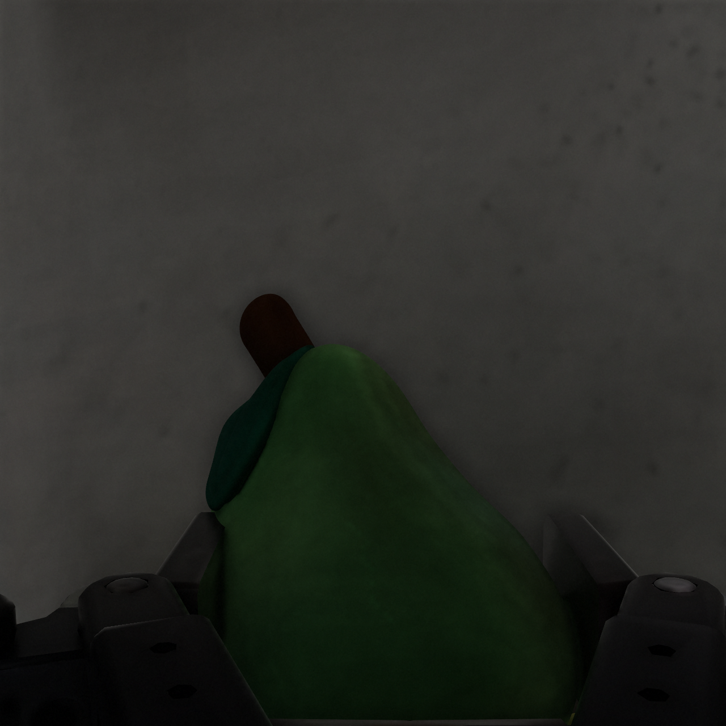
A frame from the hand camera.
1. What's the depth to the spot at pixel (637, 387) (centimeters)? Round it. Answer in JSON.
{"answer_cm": 17}
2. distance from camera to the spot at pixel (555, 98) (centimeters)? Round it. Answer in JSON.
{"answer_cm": 18}
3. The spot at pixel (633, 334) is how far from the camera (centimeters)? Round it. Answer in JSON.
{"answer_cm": 17}
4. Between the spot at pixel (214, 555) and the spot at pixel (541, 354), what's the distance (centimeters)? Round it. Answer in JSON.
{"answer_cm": 8}
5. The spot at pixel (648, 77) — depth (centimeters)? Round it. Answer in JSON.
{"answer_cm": 18}
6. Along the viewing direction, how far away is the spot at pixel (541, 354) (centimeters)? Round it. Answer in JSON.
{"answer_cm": 18}
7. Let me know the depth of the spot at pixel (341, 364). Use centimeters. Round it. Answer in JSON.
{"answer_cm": 15}
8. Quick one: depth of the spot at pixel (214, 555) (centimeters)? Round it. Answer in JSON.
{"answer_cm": 13}
